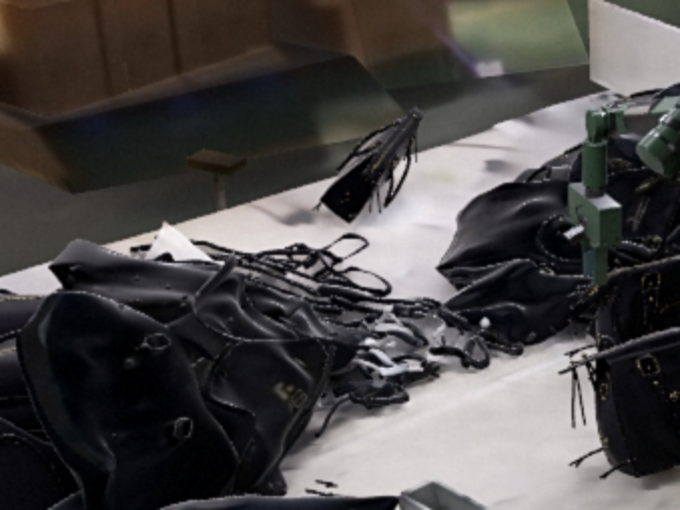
Need to know the nearer one: the spot at pixel [538, 392] or the grey tape dispenser located at [422, 506]. Format: JSON
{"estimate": "grey tape dispenser located at [422, 506]"}
is the camera less than 100 centimeters away from the spot at pixel [191, 472]
Format: JSON
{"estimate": false}
Is the spot at pixel [584, 340] or the spot at pixel [414, 460] the nearer one? Format: JSON
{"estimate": "spot at pixel [414, 460]"}
what's the real distance the spot at pixel [29, 480] to the grey tape dispenser located at [422, 506]
Give it in cm. Roughly is fine. Format: JSON
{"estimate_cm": 62}
Tell me how far into the scene the spot at pixel [618, 352] sits, measured from the camera. Give it in cm. Roughly is fine. Format: JSON
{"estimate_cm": 259}
Work out how far the spot at pixel [538, 392] is from the spot at pixel [191, 472]. Give it in cm. Roughly is fine. Format: JSON
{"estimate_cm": 74}
Report the point-to-point distance between the spot at pixel [584, 340] and the spot at pixel [165, 452]. Give it in cm. Roughly is fine. Format: JSON
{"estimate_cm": 100}
